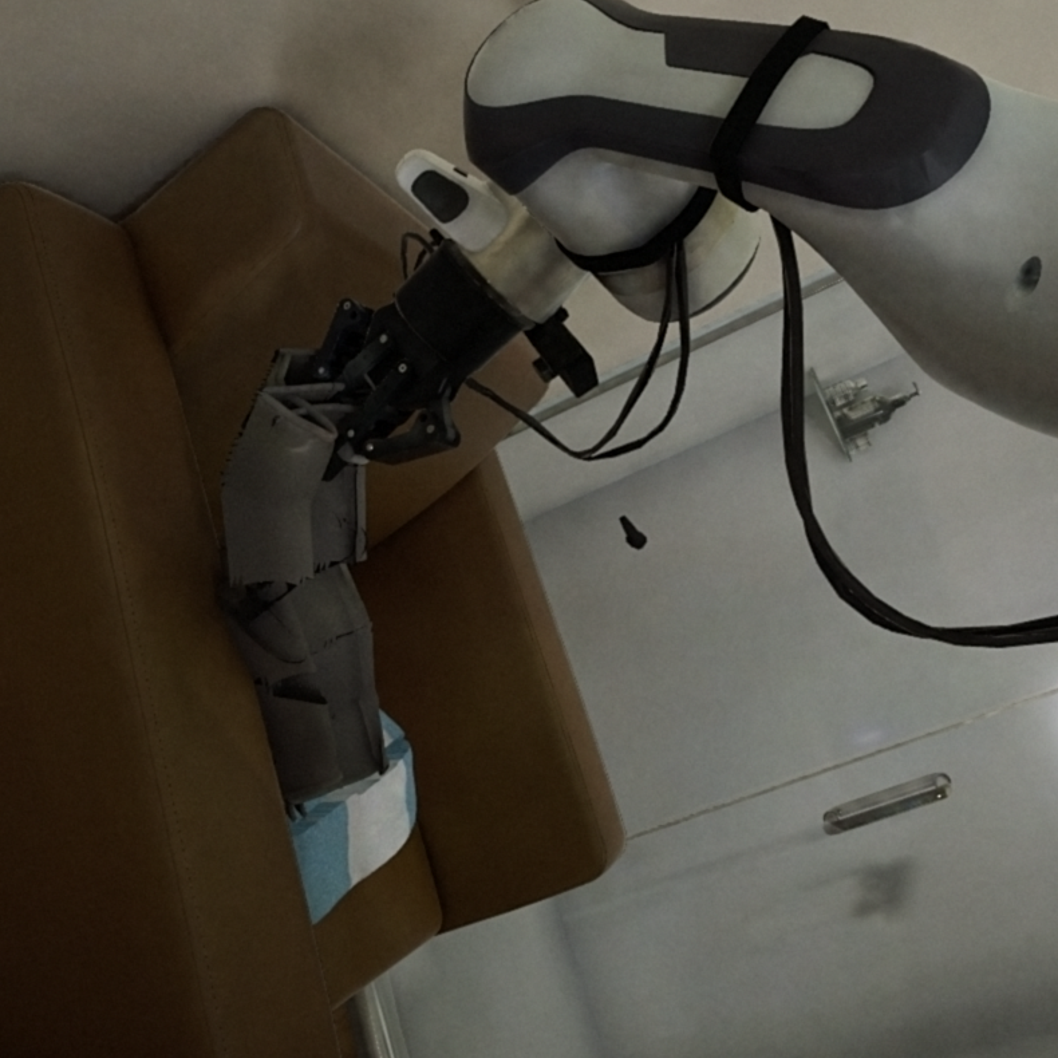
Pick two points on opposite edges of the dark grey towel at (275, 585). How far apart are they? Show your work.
Real span ≈ 10.4 cm
Endpoints: (217, 588), (353, 582)
Span in the image = √((353 − 217)² + (588 − 582)²) = 136 px
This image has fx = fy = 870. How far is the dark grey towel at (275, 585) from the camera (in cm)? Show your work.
Distance from the camera = focal length × real span ÷ span in the image = 870 × 10.4 ÷ 136 = 66.5 cm
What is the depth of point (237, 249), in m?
0.704
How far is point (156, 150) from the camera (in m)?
0.737
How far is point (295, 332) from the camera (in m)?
0.777
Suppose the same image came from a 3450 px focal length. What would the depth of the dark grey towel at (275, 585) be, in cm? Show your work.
Distance from the camera = focal length × real span ÷ span in the image = 3450 × 10.4 ÷ 136 = 263.8 cm
